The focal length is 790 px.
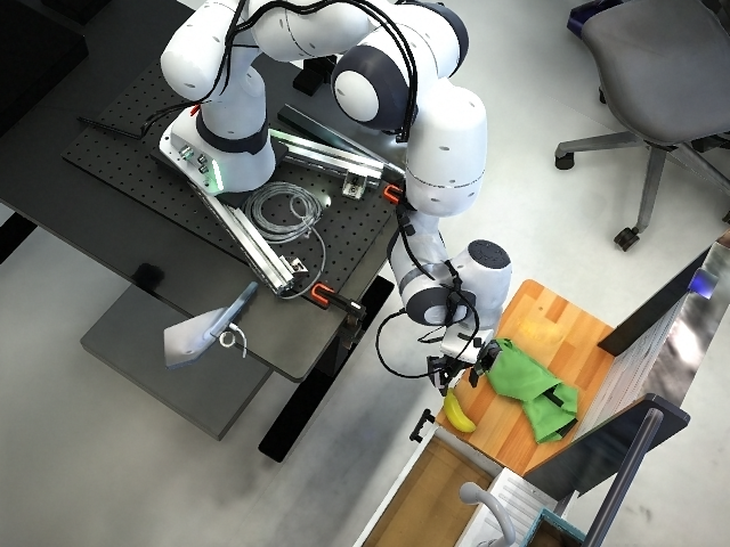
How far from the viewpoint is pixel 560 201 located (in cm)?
252.7

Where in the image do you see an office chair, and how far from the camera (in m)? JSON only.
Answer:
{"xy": [659, 45], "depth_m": 2.194}

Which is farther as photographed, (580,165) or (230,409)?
(580,165)

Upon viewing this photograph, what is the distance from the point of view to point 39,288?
7.258 feet

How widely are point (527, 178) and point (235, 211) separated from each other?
1.34 m

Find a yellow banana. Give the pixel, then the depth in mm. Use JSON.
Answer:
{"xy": [455, 411], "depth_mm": 1527}

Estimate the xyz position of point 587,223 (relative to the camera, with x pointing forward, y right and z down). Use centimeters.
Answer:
(249.6, 70.3, -15.7)

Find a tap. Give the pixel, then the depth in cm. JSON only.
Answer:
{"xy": [475, 495], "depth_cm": 131.4}

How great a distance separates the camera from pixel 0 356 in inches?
83.09

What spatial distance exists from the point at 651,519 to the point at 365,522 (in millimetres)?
754

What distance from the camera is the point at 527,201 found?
2.52m

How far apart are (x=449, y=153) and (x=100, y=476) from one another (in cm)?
140.2

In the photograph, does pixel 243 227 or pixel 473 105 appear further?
pixel 243 227

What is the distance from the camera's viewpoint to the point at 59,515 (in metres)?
1.94

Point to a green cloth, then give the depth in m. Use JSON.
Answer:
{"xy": [560, 399], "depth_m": 1.569}

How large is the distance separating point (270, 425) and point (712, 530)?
3.908 ft

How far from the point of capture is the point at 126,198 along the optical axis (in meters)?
1.52

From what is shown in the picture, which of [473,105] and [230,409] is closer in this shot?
[473,105]

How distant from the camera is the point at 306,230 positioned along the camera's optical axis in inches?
59.39

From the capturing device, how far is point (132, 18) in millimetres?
1739

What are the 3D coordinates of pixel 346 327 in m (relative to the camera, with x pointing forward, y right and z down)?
(1.480, -0.035, 0.101)
